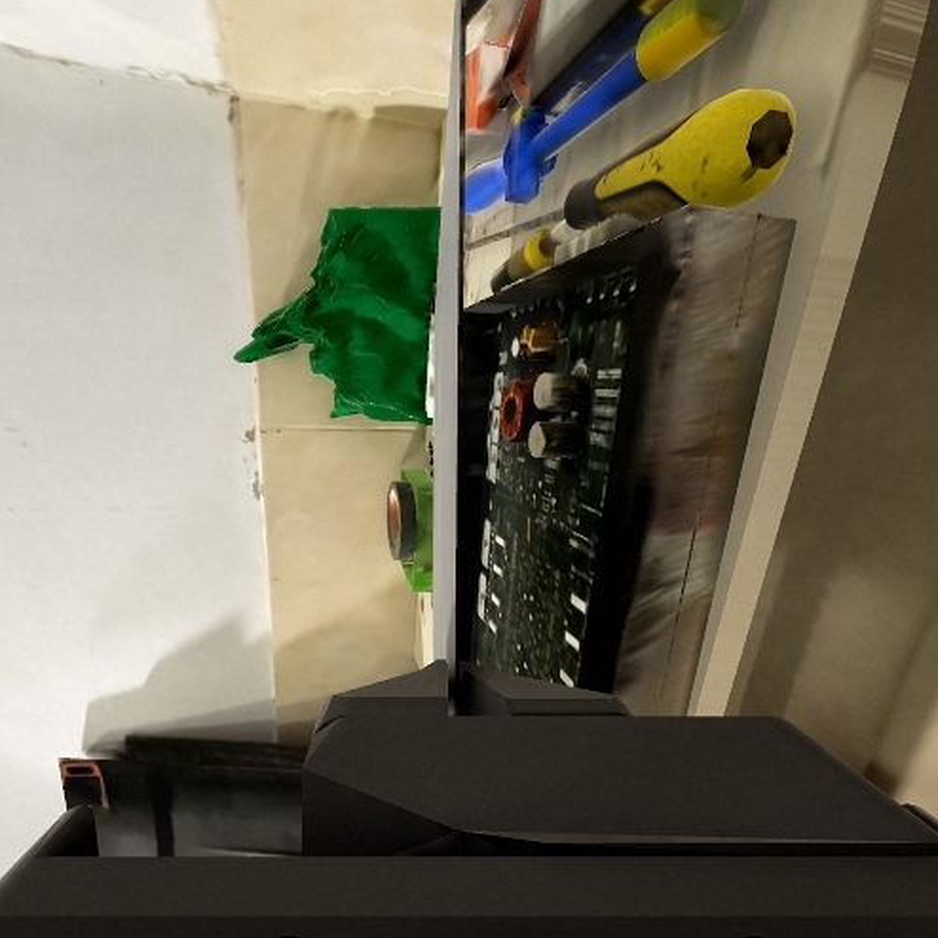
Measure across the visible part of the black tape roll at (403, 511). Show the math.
Physical span ≈ 10.3 cm
Edge pixels: (402, 480), (402, 560)
Apparent span = 560 − 480 = 80 px
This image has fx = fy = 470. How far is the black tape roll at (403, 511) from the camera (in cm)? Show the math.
Distance = focal length × physical span / apparent span = 470 × 10.3 / 80 = 60.5 cm
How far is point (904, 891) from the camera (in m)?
0.042
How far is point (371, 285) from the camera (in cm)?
52.8
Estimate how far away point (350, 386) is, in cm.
56.0
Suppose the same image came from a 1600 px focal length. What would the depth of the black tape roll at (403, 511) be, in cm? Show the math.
Distance = focal length × physical span / apparent span = 1600 × 10.3 / 80 = 206.0 cm
